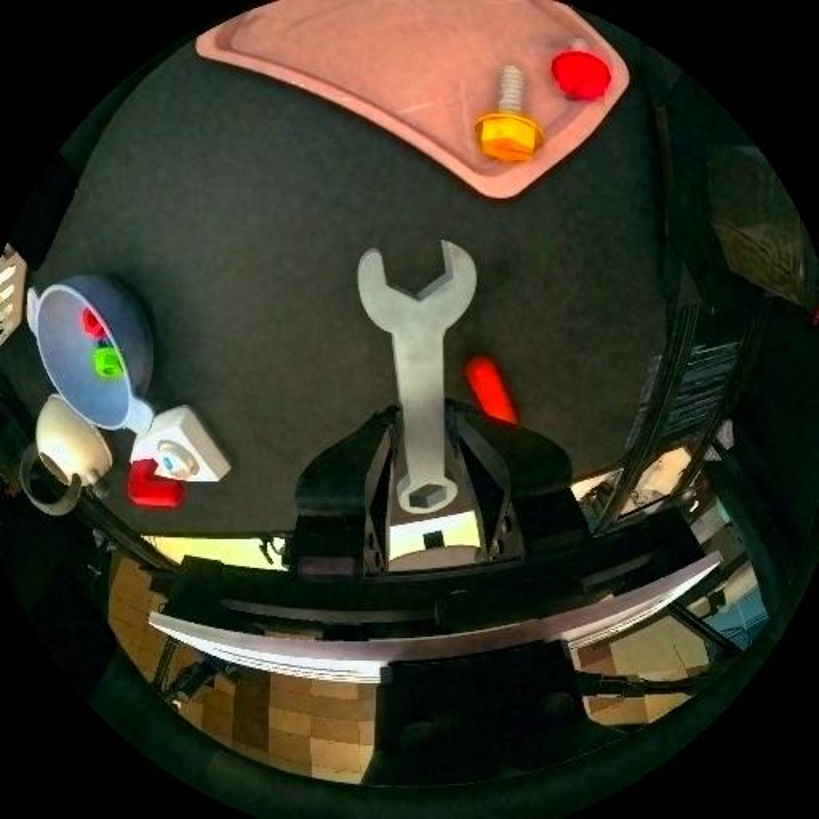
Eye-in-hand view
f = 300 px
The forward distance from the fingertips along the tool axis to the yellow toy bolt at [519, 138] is 18mm.
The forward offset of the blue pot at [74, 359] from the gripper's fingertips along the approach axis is 27mm.
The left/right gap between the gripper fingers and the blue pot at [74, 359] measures 289mm to the left.
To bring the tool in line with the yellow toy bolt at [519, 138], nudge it right.
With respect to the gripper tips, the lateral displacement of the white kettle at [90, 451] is 352mm to the left.
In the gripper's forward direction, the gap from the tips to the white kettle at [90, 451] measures 22mm.
